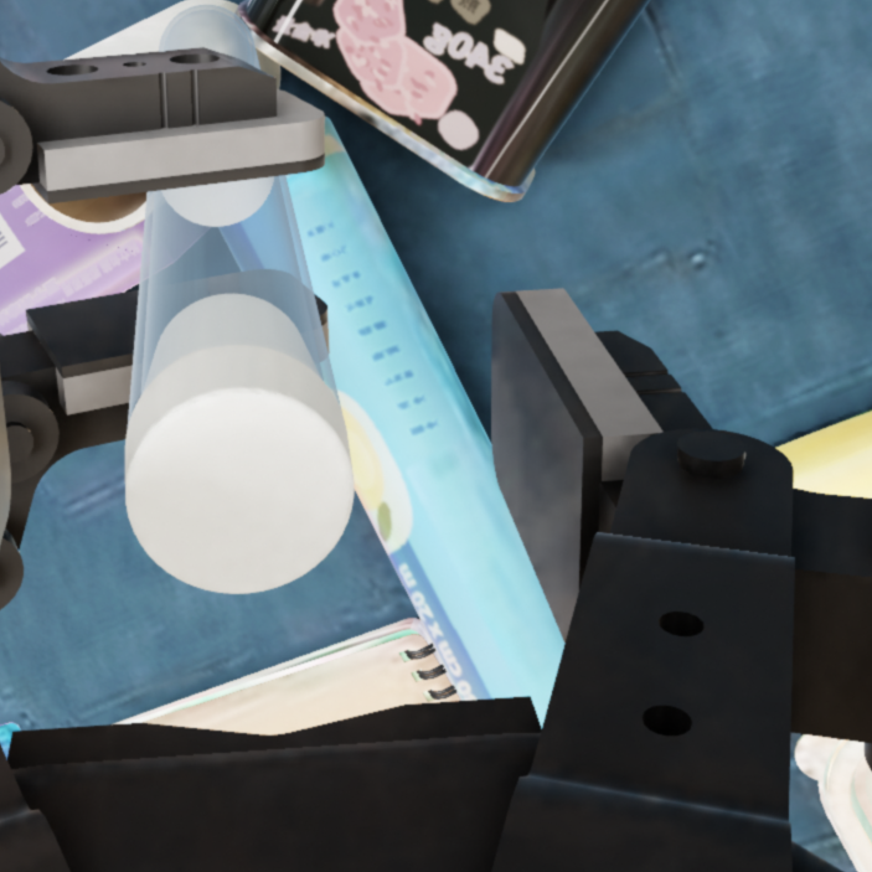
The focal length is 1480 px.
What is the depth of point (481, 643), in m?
0.456
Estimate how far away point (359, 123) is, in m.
0.460
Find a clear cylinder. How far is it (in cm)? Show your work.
Location: (249, 243)
Edges: (137, 304), (313, 293)
Size in the image = √((313 − 137)² + (304 − 293)²) = 176 px
True size ≈ 1.9 cm
Distance from the camera = focal length × true size / size in the image = 1480 × 1.9 / 176 = 16.0 cm
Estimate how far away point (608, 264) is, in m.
0.454
